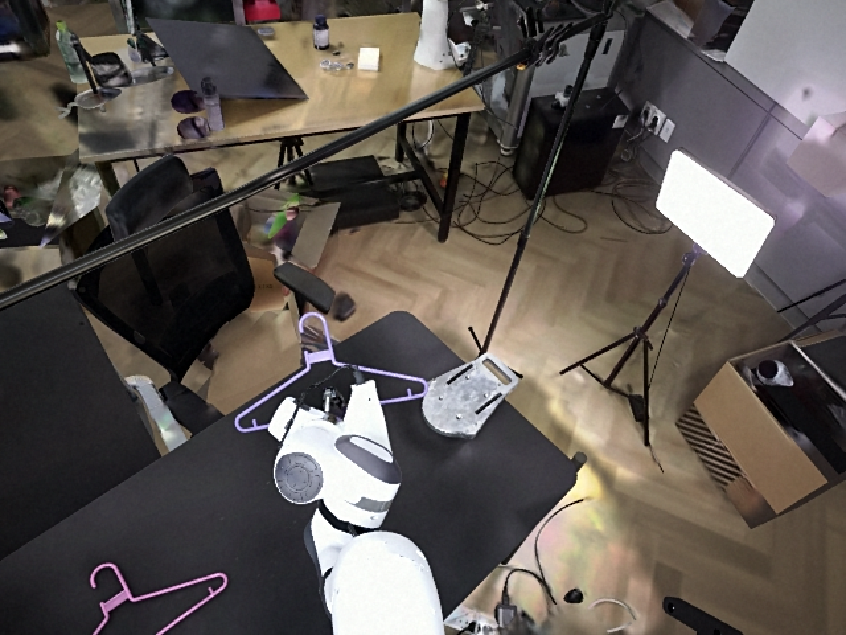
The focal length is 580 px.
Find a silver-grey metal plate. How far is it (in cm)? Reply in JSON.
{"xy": [439, 401], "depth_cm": 152.2}
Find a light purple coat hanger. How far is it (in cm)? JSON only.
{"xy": [321, 357], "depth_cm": 111.3}
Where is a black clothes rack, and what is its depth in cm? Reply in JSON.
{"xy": [76, 269], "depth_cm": 75.5}
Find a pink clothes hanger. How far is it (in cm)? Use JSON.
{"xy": [103, 606], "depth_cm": 117.3}
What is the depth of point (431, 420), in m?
1.49
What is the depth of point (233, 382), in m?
1.72
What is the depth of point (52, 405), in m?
1.44
